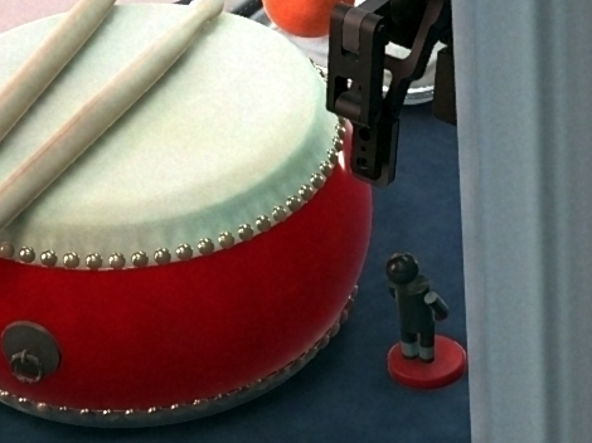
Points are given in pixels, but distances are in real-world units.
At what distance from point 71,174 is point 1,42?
0.134m

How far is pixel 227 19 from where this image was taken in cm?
182.4

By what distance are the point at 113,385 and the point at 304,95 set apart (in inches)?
7.08

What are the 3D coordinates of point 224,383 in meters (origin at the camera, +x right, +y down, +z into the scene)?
(-0.035, 0.080, 1.724)

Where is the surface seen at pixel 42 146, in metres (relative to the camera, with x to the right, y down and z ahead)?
(-0.124, -0.037, 1.705)

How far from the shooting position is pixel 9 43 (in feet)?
5.964

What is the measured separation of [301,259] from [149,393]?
99mm

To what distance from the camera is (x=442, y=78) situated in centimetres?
174.1

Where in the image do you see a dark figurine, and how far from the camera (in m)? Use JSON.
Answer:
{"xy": [430, 370], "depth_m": 1.761}

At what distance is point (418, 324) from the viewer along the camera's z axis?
174.9 cm

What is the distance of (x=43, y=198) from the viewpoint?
1.698m

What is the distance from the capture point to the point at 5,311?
169.6 centimetres

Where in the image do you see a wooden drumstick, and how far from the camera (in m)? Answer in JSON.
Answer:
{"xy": [122, 92], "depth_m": 1.744}

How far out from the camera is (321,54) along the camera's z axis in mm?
2025

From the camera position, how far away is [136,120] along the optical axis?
1.750 metres

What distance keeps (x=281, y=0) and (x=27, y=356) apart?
39.0 cm
